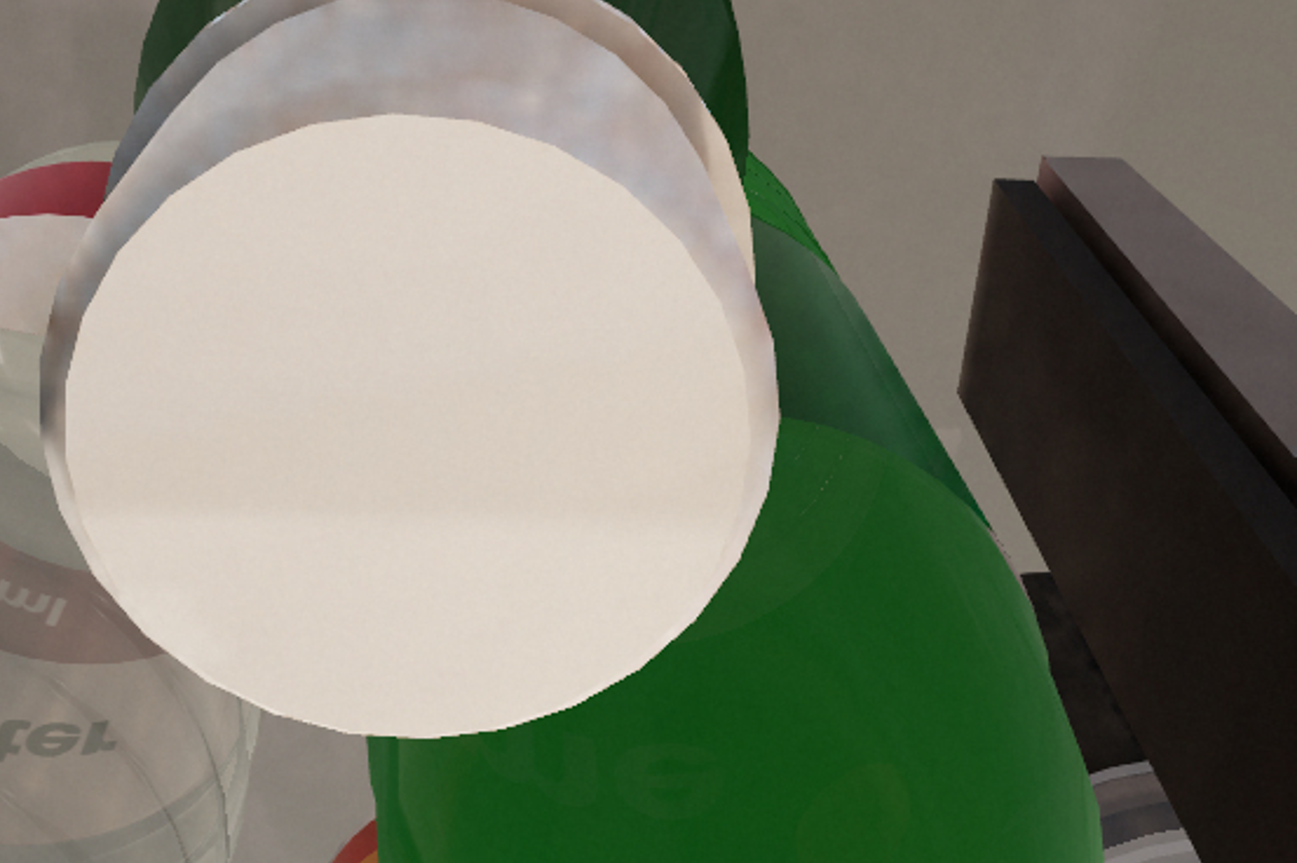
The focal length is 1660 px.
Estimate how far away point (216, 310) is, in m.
0.063
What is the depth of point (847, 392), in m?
0.133
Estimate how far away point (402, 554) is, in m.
0.067
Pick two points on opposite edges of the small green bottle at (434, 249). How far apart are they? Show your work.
Physical size ≈ 2.6 cm
Edge pixels: (77, 249), (752, 249)
Apparent size = 752 - 77 = 675 px
